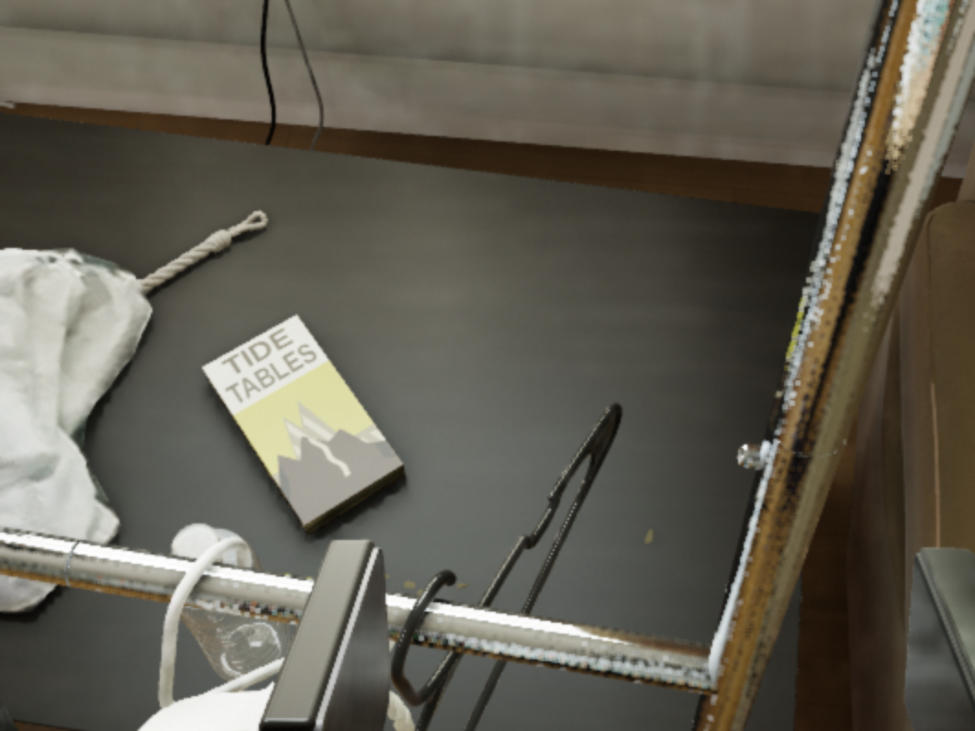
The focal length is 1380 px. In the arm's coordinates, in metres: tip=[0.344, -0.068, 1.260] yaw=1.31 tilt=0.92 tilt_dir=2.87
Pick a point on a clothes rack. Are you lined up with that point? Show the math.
Clothes rack: pixel (878, 179)
Where the gripper would land if lowered vertically: below the image
Error right in the image ≈ 0.060 m
Error up in the image ≈ 0.129 m
Image right, in the arm's axes = (cos(yaw), sin(yaw)) = (cos(1.31), sin(1.31)) = (0.258, 0.966)
Image up, in the arm's axes = (-sin(yaw), cos(yaw)) = (-0.966, 0.258)
Move = error right × image right + error up × image up = 0.060 × (0.258, 0.966) + 0.129 × (-0.966, 0.258) = (-0.109, 0.091) m
Target = tip + move = (0.344, -0.068) + (-0.109, 0.091) = (0.235, 0.023) m
Distance to move = √((-0.109)² + 0.091²) = 0.142 m
Lined up (within 0.02 m)? 0.142 ≥ 0.02, so no
